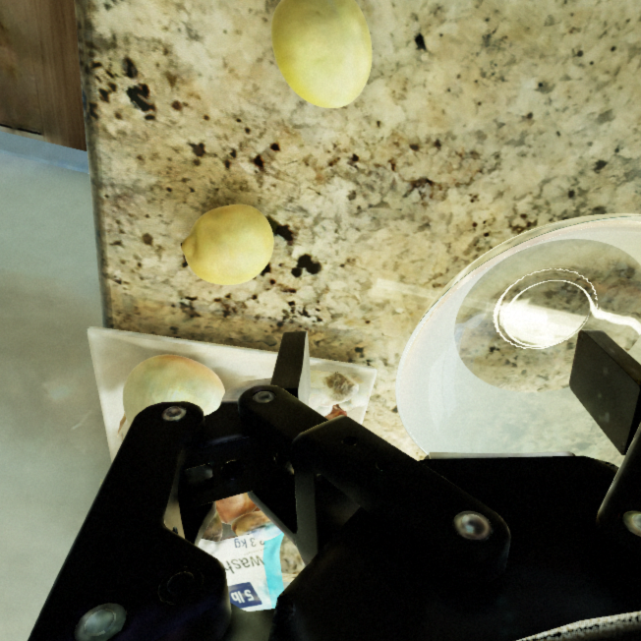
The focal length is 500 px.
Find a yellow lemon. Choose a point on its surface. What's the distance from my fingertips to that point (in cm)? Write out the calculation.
Where the fingertips would meet: pixel (436, 342), depth ≈ 17.3 cm
Yellow lemon: pixel (340, 51), depth ≈ 29.4 cm
Forward = object depth - fingertip depth = 29.4 - 17.3 = 12.1 cm
Right of the fingertips ≈ -4.0 cm
Down from the fingertips ≈ -16.8 cm
Total distance = √(forward² + right² + down²) = √(12.1² + (-4.0)² + (-16.8)²) = 21.1 cm
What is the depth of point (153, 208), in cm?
41.3
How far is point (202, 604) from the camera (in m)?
0.07
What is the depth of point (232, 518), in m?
0.55
